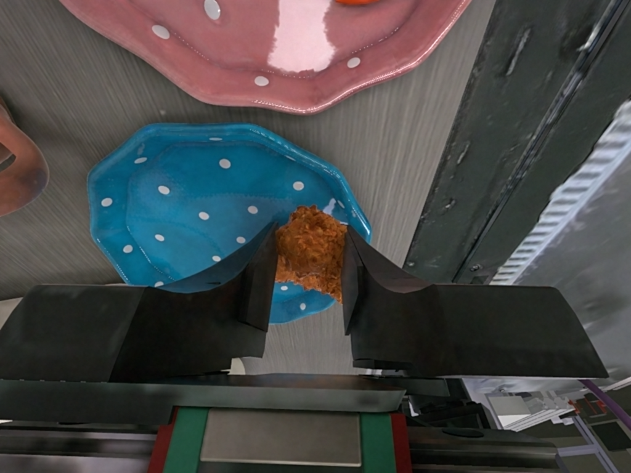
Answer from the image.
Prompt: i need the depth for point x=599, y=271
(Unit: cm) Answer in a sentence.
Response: The camera is separated from point x=599, y=271 by 25.1 cm.

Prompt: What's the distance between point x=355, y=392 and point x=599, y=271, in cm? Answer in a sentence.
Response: The distance of point x=355, y=392 from point x=599, y=271 is about 36.9 cm.

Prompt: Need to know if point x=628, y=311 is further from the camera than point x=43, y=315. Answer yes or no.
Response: Yes

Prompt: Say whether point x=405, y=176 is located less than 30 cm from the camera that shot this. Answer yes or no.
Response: Yes

